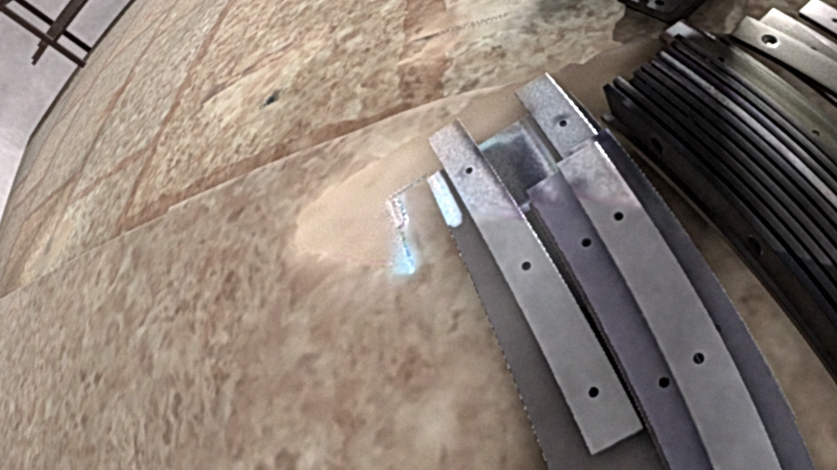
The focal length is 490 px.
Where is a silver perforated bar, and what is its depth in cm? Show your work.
Position in the image: (550, 292)
Opposite edges: (513, 293), (557, 270)
Size in pixels = √((557 − 513)² + (293 − 270)²) = 50 px
Physical size ≈ 2.1 cm
Distance = focal length × physical size / size in pixels = 490 × 2.1 / 50 = 20.6 cm
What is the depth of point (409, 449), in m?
0.226
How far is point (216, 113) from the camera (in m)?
0.757
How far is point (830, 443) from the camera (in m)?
0.123
